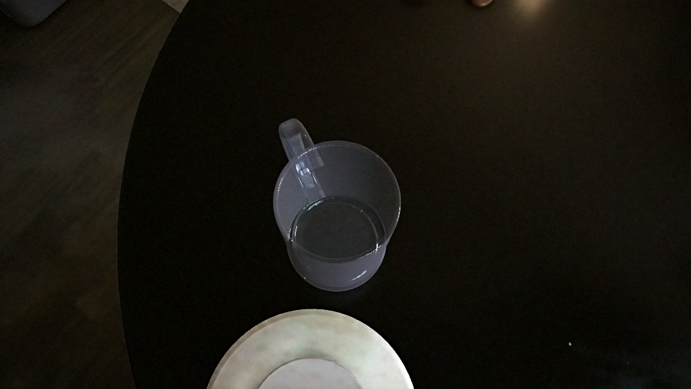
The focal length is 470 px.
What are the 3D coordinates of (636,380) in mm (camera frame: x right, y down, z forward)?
(264, 169, 430)

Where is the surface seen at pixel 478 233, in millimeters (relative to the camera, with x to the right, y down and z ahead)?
(131, 38, 467)

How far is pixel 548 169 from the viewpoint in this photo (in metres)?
0.488

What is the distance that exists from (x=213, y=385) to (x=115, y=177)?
1.185 metres

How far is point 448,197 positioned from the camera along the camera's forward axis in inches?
18.78

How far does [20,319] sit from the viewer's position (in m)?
1.156

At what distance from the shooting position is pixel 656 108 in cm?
51.1

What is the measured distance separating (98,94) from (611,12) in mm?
1281

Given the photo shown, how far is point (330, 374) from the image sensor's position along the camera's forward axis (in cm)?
22.9

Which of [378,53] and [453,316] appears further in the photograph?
[378,53]

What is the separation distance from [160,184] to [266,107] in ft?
0.439

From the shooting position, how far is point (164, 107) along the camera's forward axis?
0.500 metres

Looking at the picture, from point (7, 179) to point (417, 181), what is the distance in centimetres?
124.7

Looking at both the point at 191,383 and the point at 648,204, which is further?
the point at 648,204

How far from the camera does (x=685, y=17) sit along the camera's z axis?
0.547 meters

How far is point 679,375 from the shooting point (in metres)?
0.432

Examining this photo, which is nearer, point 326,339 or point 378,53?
point 326,339
